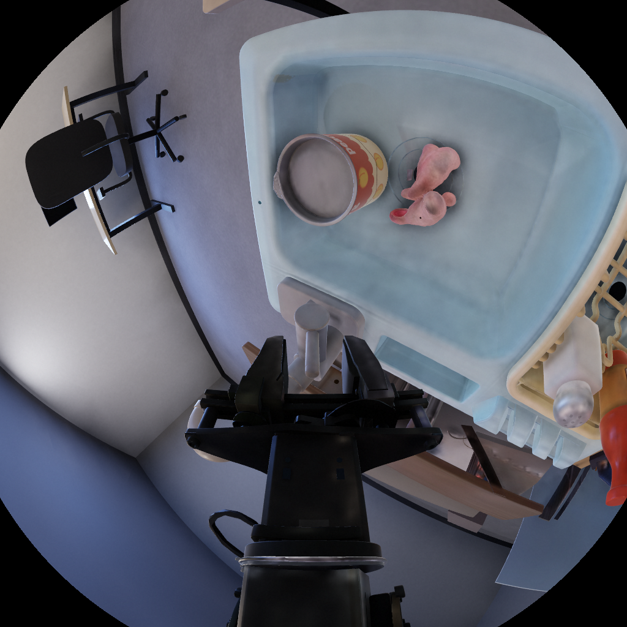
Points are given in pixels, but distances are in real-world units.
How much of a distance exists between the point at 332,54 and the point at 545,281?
178 millimetres

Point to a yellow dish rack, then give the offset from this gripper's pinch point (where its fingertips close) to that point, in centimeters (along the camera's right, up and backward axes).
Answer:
(533, 395), offset (15.9, -3.7, 1.5)

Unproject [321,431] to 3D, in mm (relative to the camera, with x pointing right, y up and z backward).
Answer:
(3, -40, -78)

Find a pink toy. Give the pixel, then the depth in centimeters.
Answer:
[429,167], 12.9 centimeters

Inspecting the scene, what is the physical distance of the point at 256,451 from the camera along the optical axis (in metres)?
0.083

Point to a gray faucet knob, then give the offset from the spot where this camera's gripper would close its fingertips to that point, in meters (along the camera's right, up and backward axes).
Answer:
[311,319], offset (-0.002, 0.019, -0.025)

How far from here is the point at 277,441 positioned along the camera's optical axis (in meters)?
0.075

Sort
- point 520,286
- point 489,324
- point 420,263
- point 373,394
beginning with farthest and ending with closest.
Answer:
1. point 420,263
2. point 489,324
3. point 520,286
4. point 373,394

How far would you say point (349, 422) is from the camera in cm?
8.4

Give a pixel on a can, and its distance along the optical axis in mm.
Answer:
(374,180), 151 mm

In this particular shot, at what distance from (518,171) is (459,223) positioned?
0.204ft

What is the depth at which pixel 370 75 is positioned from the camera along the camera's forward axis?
0.388ft

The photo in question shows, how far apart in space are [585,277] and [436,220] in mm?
103

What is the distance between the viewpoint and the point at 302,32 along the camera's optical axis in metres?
0.078

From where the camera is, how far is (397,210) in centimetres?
17.5

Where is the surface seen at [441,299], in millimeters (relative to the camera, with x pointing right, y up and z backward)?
(103, 11, -185)

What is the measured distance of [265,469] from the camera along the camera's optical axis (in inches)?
3.51

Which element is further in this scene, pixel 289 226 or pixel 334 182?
pixel 289 226

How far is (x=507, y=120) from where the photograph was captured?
0.087 m

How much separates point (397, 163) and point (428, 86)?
0.067 metres

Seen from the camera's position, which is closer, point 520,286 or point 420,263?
point 520,286
